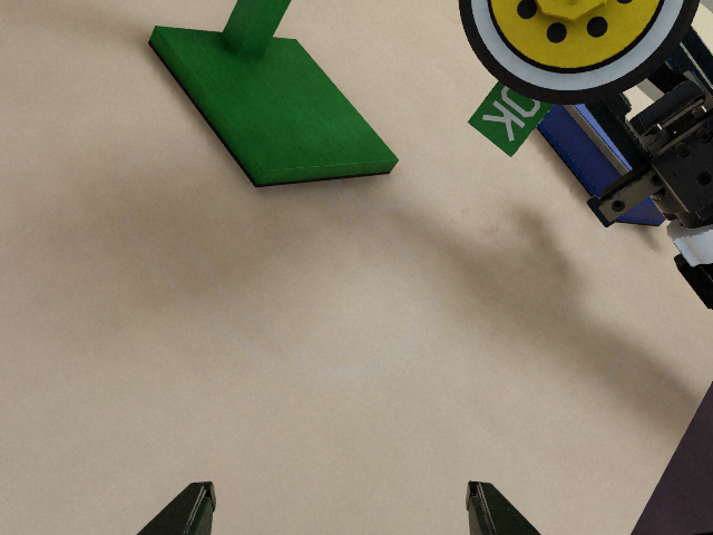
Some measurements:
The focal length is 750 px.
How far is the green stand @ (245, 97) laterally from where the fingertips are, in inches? Around 1.9 in to the left.
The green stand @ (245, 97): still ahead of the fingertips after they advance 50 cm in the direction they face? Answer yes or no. No.
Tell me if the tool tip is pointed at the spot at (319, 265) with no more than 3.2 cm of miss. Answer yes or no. No.
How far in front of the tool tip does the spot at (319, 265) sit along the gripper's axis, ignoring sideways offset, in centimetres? 16.8 cm in the pointing direction.
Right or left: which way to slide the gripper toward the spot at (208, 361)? left
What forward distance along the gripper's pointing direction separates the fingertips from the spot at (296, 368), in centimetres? About 11.1 cm along the axis.
